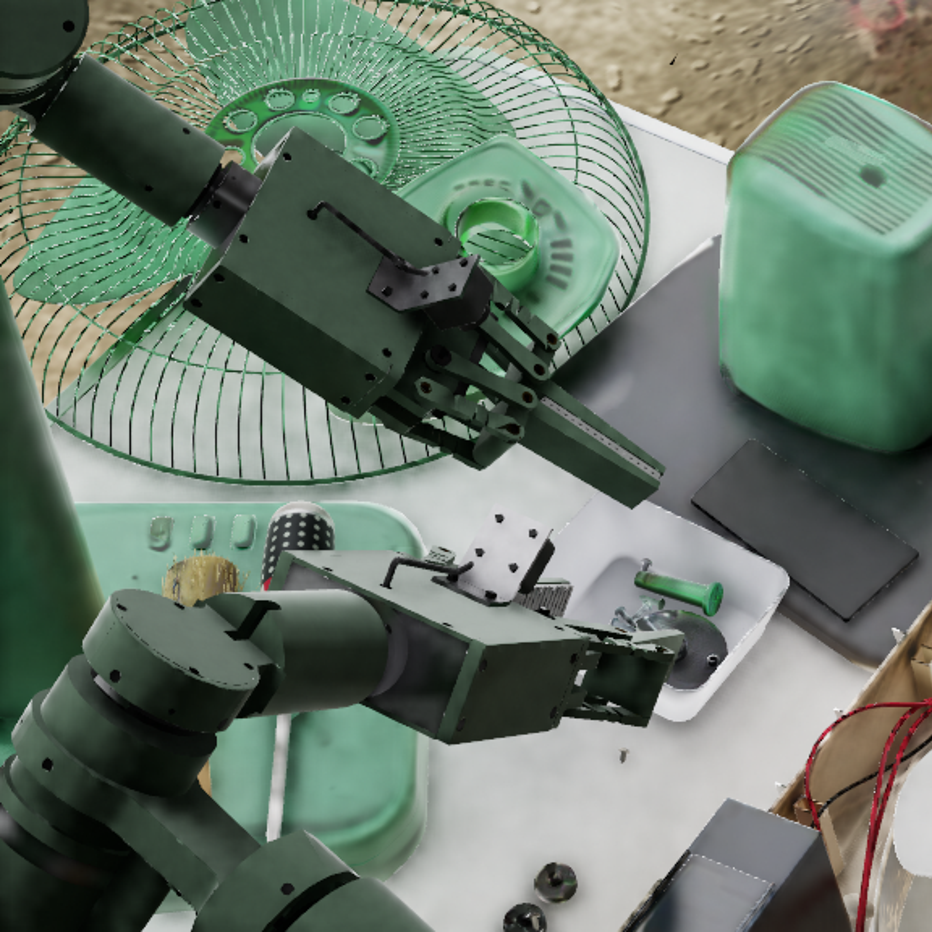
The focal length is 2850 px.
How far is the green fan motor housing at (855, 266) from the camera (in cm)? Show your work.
Physical size ~ 17.3 cm
Endpoints: (855, 87), (855, 441)
Apparent size = 441 - 87 = 354 px
Distance = focal length * physical size / apparent size = 2850 * 17.3 / 354 = 139.3 cm
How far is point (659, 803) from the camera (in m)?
1.28
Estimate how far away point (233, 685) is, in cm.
92.2
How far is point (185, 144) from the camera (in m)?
1.24
